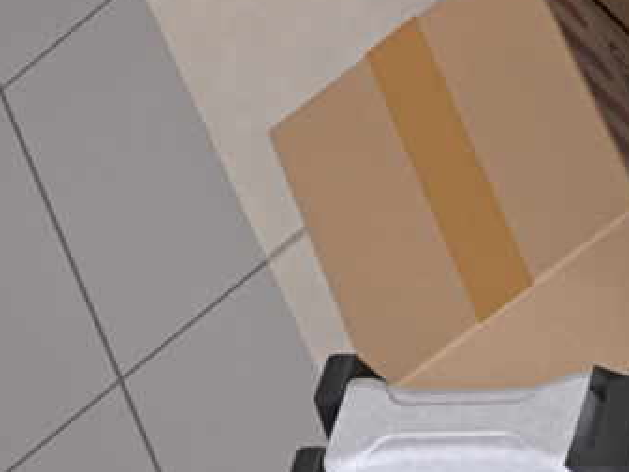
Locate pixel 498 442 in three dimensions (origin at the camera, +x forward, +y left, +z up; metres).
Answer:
(3.035, -0.107, -0.120)

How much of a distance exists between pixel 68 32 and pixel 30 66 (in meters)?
0.044

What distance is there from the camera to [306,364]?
4136mm

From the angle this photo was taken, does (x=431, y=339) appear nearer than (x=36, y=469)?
Yes

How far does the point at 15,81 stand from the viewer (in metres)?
4.553

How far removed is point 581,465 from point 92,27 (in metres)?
1.608

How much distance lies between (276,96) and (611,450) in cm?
138.0

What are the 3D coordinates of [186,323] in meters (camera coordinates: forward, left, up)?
(4.249, 0.104, -0.071)

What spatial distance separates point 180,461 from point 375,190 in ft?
1.508

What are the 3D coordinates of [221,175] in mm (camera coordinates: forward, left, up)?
(4319, 76, 50)

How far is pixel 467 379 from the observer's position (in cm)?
367.8

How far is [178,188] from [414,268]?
0.656 m

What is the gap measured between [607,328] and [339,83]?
1.056 ft

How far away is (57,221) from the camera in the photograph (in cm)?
441.8

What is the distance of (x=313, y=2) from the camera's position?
14.316 ft

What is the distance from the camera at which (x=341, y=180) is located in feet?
12.515

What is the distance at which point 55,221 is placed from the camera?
173.98 inches

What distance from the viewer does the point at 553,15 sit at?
377.0 cm

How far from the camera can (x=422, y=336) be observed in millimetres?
3676
